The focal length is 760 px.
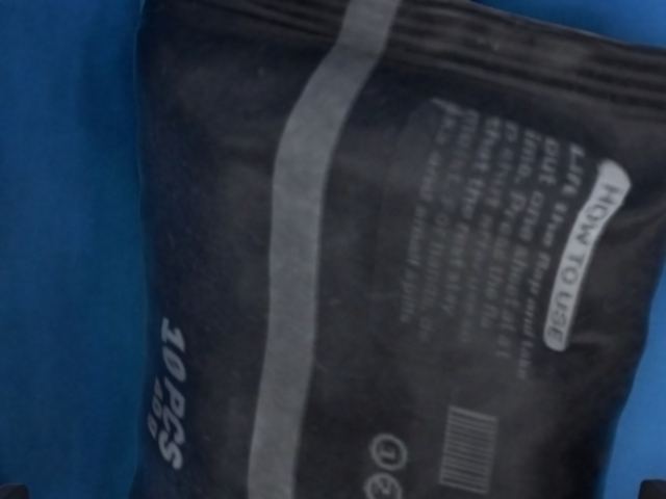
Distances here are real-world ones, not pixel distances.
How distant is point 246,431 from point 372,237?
0.034m

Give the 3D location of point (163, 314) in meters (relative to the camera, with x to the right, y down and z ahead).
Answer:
(-0.025, 0.010, 0.113)

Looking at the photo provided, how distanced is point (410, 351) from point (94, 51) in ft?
0.226

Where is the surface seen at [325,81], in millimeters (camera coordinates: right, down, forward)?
(-1, -22, 98)

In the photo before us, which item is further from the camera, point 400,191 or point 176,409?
point 176,409

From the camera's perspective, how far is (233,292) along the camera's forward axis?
102 millimetres

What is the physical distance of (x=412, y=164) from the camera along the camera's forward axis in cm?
9.1

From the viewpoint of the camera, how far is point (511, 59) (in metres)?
0.099

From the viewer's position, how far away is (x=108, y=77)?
0.123 m

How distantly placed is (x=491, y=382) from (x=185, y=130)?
52 millimetres

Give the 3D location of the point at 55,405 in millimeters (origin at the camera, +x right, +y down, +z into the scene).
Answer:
(-44, 25, 120)

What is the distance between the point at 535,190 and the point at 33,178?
7.0 cm

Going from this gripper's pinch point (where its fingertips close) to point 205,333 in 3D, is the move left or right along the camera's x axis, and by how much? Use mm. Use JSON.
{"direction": "left", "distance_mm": 18}

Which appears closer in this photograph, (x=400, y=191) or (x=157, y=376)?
(x=400, y=191)

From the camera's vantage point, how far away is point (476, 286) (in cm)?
9.2

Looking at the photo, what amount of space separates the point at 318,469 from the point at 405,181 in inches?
1.59

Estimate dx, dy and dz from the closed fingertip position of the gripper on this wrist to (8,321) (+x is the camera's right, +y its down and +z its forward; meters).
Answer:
(-0.047, -0.028, 0.001)

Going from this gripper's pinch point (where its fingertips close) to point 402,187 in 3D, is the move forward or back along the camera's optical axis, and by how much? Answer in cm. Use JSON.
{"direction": "back", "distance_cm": 1.8}

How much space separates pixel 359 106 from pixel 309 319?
28 millimetres

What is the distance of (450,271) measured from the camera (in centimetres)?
9.1

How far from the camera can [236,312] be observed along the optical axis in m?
0.102

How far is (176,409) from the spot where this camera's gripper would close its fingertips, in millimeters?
28

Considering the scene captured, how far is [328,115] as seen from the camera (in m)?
0.095

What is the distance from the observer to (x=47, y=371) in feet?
0.385

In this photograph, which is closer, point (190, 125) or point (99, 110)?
point (190, 125)
